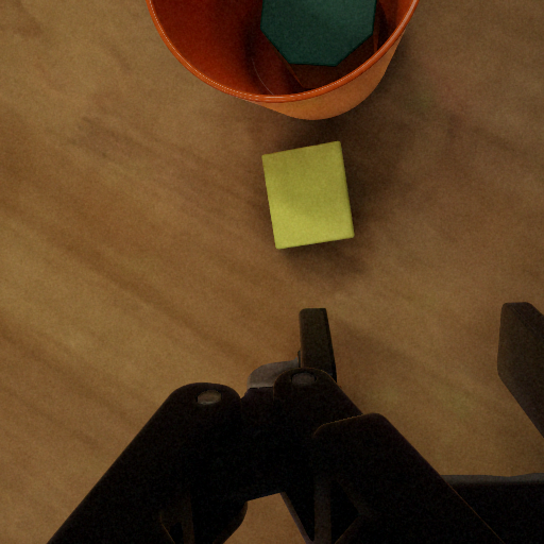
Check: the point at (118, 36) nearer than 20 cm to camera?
No

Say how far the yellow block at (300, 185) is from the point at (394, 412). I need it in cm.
9.9 cm

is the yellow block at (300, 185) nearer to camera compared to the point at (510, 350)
No

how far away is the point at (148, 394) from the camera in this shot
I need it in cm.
26.8 cm

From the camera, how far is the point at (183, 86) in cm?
25.6 cm

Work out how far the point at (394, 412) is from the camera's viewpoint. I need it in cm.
24.9 cm

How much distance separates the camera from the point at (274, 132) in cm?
25.1 cm

